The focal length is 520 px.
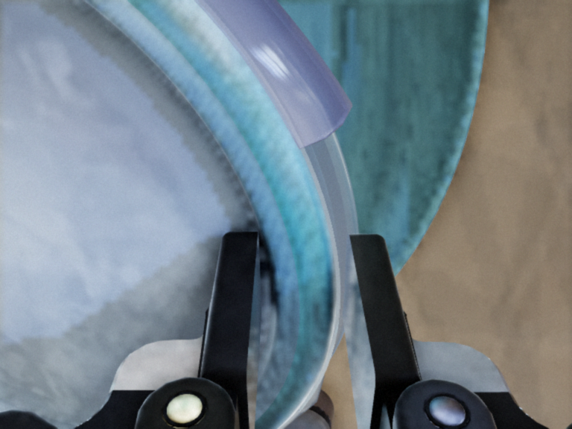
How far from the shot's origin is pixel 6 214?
0.394ft

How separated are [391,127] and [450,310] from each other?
7.3cm

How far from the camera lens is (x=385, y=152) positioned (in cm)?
14.3

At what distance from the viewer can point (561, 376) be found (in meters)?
0.180

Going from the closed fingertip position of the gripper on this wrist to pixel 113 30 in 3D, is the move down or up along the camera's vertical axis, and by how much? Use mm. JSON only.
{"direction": "up", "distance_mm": 43}

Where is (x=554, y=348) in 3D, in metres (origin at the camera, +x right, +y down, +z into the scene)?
(0.090, 0.045, 0.175)

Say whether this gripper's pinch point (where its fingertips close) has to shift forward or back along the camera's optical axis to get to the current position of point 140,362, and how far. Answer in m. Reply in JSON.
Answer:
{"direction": "back", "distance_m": 0.032}

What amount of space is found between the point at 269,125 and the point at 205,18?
19 millimetres

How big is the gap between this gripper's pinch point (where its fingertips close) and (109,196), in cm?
4.3

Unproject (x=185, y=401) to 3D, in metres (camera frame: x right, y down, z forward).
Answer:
(-0.012, 0.023, 0.063)

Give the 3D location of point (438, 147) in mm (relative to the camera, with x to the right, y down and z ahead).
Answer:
(39, -17, 132)

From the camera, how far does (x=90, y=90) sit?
0.312ft

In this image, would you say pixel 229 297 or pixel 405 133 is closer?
pixel 229 297

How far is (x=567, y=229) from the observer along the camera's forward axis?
0.502ft

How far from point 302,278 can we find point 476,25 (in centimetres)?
6.7

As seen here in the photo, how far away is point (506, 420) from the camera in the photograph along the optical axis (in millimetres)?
67

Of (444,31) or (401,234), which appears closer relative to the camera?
(444,31)

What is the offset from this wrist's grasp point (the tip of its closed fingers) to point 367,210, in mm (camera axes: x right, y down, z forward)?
(21, -13, 45)

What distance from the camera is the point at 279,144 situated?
0.282ft

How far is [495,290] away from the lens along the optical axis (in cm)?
16.9

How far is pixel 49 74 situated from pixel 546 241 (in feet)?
0.460

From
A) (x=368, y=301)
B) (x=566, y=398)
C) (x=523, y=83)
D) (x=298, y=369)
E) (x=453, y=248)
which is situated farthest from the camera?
(x=566, y=398)

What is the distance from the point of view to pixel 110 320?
0.428 ft

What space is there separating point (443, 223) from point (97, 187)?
0.103 meters

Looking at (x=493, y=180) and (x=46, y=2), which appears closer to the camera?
(x=46, y=2)

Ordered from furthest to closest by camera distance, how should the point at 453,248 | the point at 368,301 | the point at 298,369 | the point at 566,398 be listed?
the point at 566,398
the point at 453,248
the point at 298,369
the point at 368,301

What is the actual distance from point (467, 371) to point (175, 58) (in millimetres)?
64
